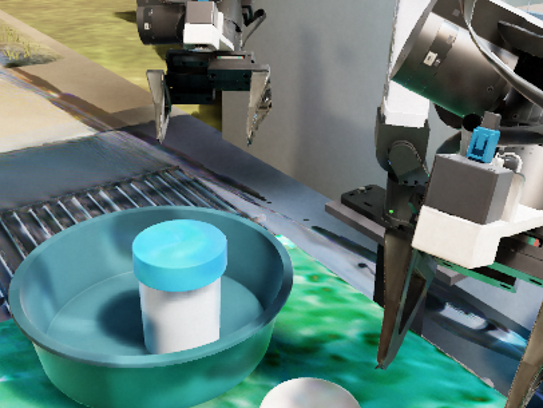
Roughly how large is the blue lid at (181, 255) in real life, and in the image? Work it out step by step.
Actual size: about 8.2 cm
Endpoints: (132, 255), (225, 255)
Apparent size = 225 - 132 = 93 px
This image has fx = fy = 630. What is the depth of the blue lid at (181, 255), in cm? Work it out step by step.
Distance from the camera = focal length * actual size / apparent size = 630 * 8.2 / 93 = 55.5 cm
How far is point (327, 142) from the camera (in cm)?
215.5
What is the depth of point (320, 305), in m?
0.674
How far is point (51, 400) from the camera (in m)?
0.540
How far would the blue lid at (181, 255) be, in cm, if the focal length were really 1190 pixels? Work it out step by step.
Distance from the camera = focal length * actual size / apparent size = 1190 * 8.2 / 93 = 104.9 cm
